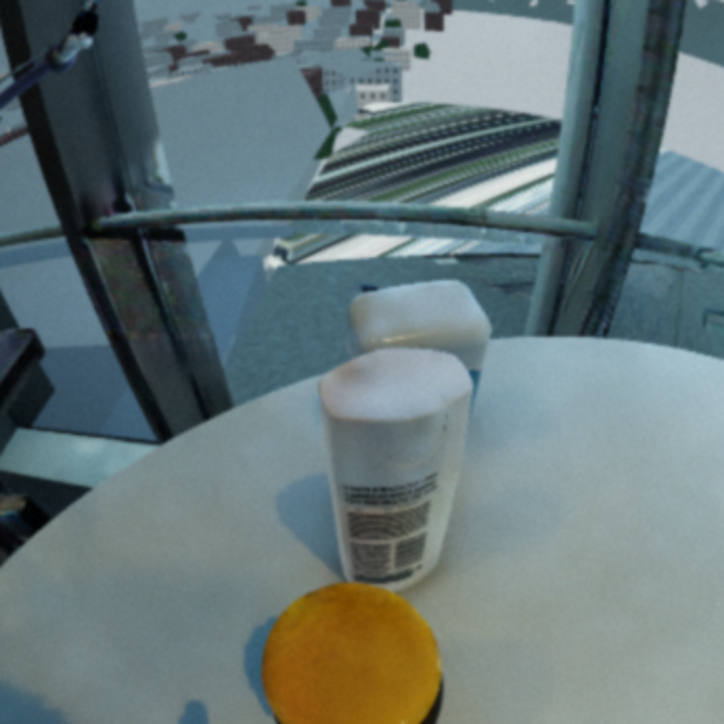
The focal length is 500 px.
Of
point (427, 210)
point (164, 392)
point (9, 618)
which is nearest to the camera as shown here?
point (9, 618)

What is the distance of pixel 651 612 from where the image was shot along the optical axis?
0.622 feet

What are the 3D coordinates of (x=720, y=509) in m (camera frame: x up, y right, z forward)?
(-0.078, 0.211, 0.229)

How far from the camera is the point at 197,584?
0.212 metres

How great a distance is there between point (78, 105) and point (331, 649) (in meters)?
1.049

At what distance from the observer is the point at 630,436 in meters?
0.274

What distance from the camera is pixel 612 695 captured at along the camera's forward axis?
0.531 ft

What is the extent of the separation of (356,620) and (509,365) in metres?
0.253

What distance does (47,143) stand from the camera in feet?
2.439

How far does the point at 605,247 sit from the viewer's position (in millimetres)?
756

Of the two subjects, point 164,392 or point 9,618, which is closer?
point 9,618

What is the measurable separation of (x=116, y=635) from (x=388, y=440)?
17.1 centimetres

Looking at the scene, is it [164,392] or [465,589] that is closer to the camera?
[465,589]

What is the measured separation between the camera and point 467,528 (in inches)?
9.16

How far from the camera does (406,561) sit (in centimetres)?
19.0

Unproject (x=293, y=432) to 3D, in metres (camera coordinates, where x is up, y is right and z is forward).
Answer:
(-0.040, -0.039, 0.284)

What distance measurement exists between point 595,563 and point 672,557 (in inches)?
1.87
